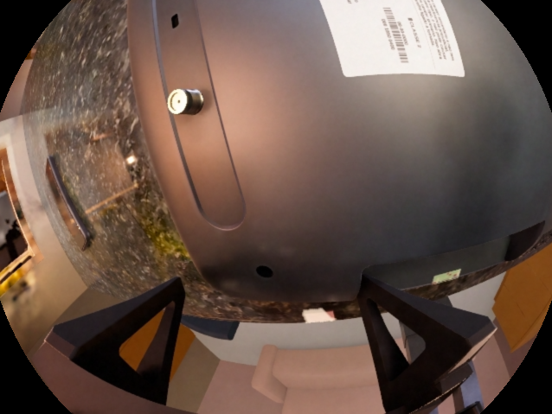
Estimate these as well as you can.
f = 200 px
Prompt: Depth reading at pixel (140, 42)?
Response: 2.2 inches

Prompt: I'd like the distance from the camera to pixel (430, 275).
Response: 4.1 inches

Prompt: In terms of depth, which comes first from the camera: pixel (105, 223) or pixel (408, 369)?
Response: pixel (408, 369)

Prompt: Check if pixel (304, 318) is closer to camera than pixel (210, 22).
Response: no

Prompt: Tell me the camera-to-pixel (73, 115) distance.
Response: 5.3 inches

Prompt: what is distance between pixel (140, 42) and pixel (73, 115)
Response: 7.8 inches

